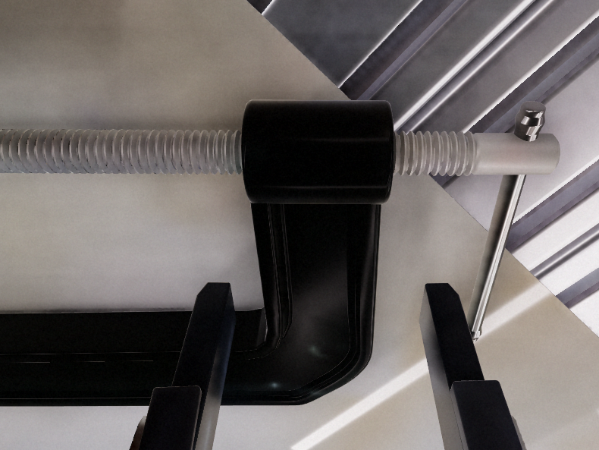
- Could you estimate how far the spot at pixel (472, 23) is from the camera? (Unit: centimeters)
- It's roughly 12.9cm from the lens.
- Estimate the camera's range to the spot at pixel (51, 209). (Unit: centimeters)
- The camera is 16.9cm from the spot at pixel (51, 209).
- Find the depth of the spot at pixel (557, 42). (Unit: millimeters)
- About 129mm from the camera.
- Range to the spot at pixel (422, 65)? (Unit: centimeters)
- 13.5cm or so.
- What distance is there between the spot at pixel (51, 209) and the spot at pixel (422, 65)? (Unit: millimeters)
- roughly 135mm
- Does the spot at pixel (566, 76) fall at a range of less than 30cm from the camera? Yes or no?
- Yes
